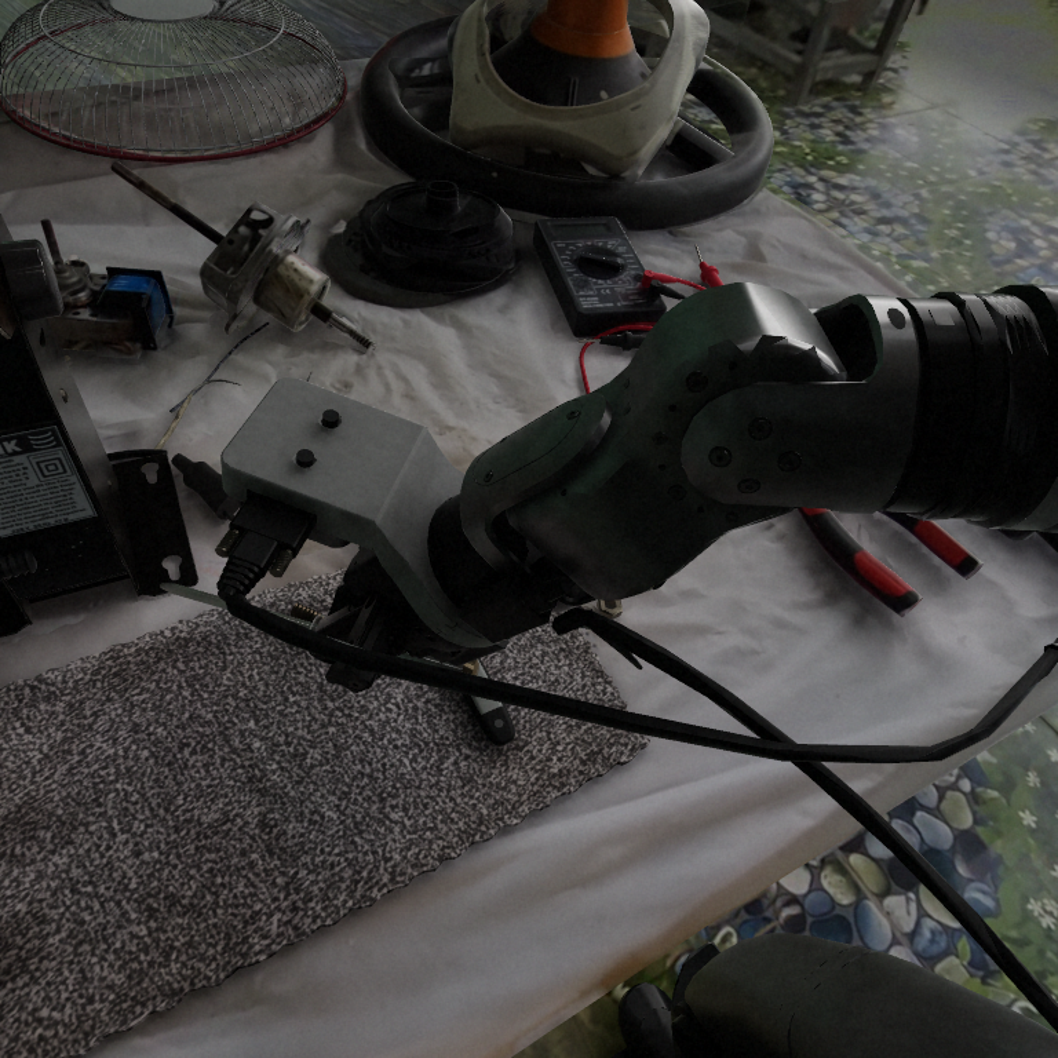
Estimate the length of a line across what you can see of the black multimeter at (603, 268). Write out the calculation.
Real span ≈ 7.7 cm
Edge pixels: (553, 291), (636, 254)
Span in pixels = sqrt((636 - 553)^2 + (291 - 254)^2) = 91 px
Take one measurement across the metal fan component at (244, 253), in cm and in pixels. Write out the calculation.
Real span ≈ 7.8 cm
Edge pixels: (201, 283), (296, 217)
Span in pixels = sqrt((296 - 201)^2 + (283 - 217)^2) = 116 px
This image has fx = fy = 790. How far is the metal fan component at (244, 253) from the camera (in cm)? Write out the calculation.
Depth = focal length * real span / span in pixels = 790 * 7.8 / 116 = 53.1 cm
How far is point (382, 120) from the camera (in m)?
0.727
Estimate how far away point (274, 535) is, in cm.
24.9
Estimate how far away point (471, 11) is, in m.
0.780
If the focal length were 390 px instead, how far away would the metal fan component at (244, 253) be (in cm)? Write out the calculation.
Depth = focal length * real span / span in pixels = 390 * 7.8 / 116 = 26.2 cm
